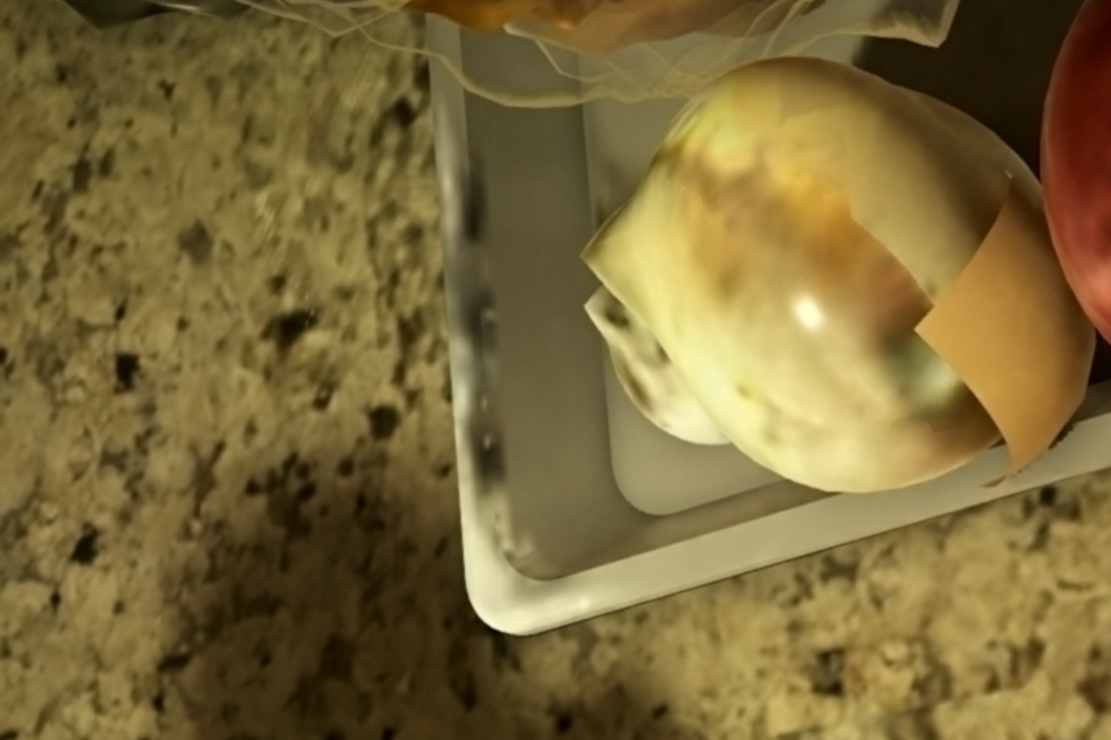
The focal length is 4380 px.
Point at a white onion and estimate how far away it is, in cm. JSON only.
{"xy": [847, 341], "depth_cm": 80.4}
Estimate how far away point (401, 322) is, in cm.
98.6
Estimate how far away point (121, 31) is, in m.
1.064
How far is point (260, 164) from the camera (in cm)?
102.4
